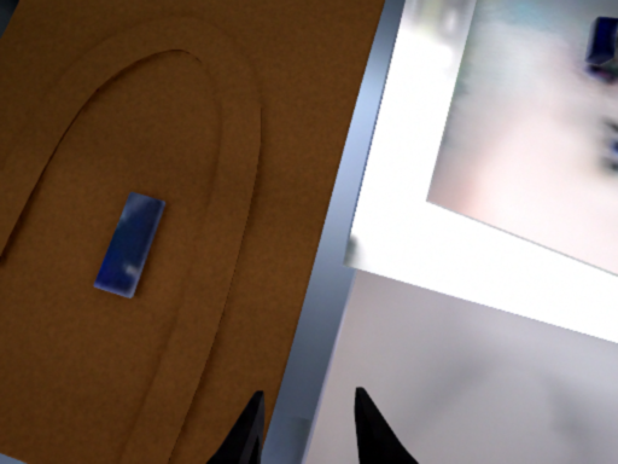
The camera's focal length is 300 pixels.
The depth of the dark blue rectangular slab seen at <117, 256> is 170 millimetres.
The camera sees point <273, 19> at a depth of 194 millimetres.
Of point <280, 4> and point <232, 371>, the shallower in depth is point <232, 371>.
